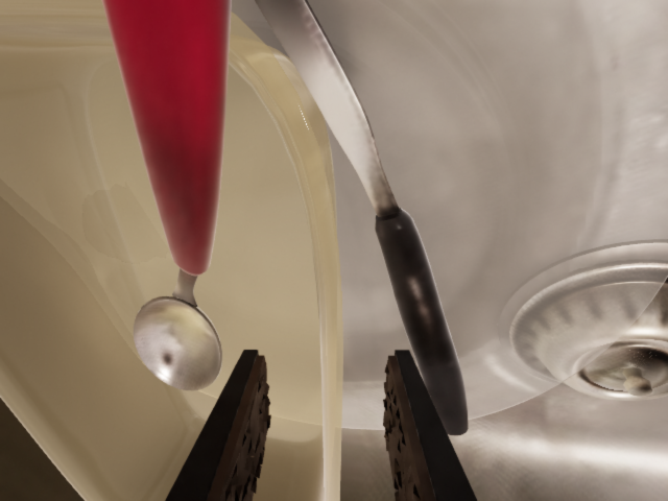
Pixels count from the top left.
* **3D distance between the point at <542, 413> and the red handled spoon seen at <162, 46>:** 21.7 cm
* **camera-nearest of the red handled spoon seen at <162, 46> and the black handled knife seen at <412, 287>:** the red handled spoon
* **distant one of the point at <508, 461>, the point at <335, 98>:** the point at <508, 461>
